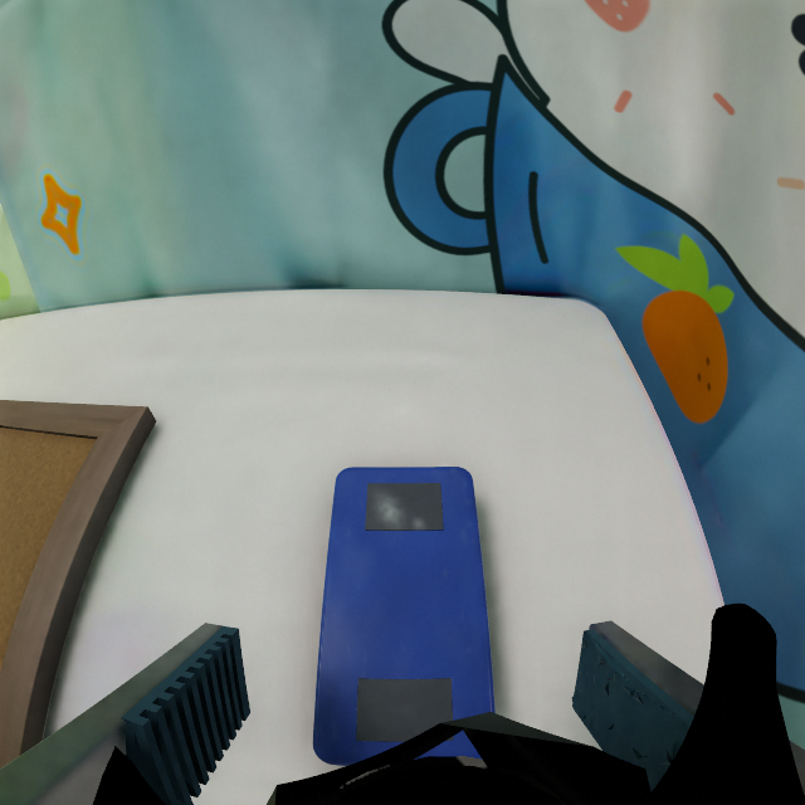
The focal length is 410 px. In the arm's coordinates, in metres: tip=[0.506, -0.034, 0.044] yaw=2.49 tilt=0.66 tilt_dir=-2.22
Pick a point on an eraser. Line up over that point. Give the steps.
Eraser: pixel (420, 588)
Spot straight below the gripper: (408, 695)
Offset right in the image ~ 0.005 m
Offset up in the image ~ 0.036 m
Image right, in the arm's axes = (cos(yaw), sin(yaw)) = (cos(2.49), sin(2.49)) = (-0.795, 0.606)
Image up, in the arm's axes = (-sin(yaw), cos(yaw)) = (-0.606, -0.795)
Move = offset right * image right + offset up * image up = 0.005 * (-0.795, 0.606) + 0.036 * (-0.606, -0.795) = (-0.026, -0.026) m
New position = tip + move = (0.506, -0.034) + (-0.026, -0.026) = (0.480, -0.060) m
Length of the move = sqrt((-0.026)**2 + (-0.026)**2) = 0.037 m
Already lined up (within 0.02 m)? 0.037 >= 0.02, so no
